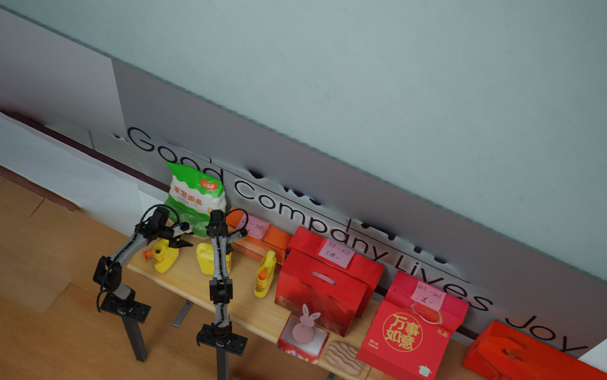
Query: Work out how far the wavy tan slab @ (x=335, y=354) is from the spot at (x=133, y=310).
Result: 3.0 ft
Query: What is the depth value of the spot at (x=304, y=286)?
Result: 9.1 ft
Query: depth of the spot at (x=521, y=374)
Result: 9.2 ft
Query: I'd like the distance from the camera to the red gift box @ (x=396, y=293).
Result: 9.1 ft
